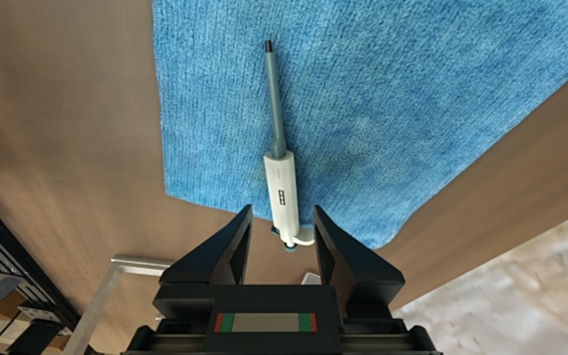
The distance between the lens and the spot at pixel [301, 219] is 24.7 centimetres.
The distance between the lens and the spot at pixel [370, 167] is 19.5 centimetres.
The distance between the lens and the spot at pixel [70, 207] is 25.9 centimetres.
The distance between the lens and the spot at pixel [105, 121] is 18.2 centimetres.
